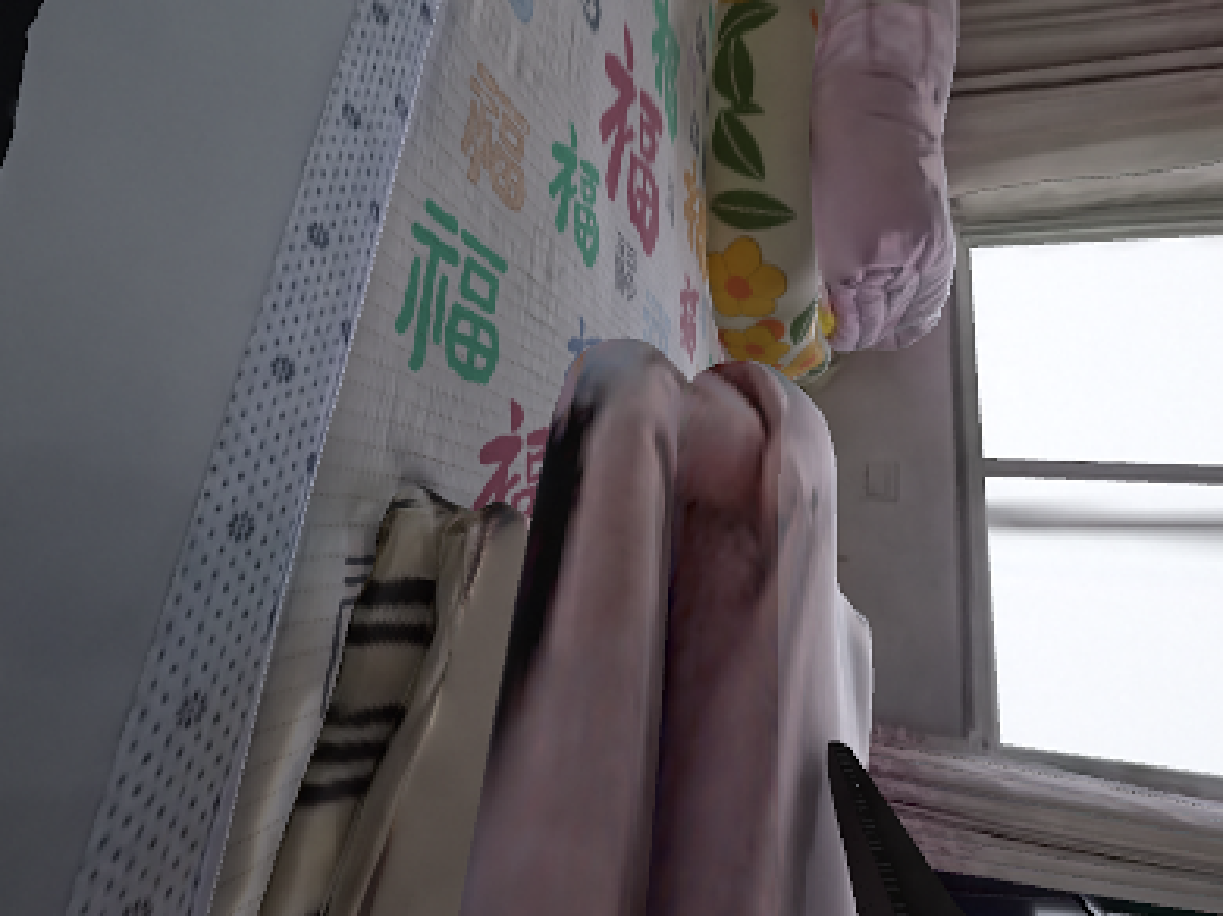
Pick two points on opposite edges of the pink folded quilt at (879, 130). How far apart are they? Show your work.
Actual size ≈ 21.4 cm
Opposite edges: (809, 130), (943, 130)
Apparent size = 943 − 809 = 134 px
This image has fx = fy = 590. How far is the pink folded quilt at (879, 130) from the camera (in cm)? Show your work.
Distance = focal length × actual size / apparent size = 590 × 21.4 / 134 = 94.2 cm
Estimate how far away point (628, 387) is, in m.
0.094
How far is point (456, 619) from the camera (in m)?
0.286
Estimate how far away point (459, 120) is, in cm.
32.3
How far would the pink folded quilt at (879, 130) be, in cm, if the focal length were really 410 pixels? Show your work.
Distance = focal length × actual size / apparent size = 410 × 21.4 / 134 = 65.5 cm
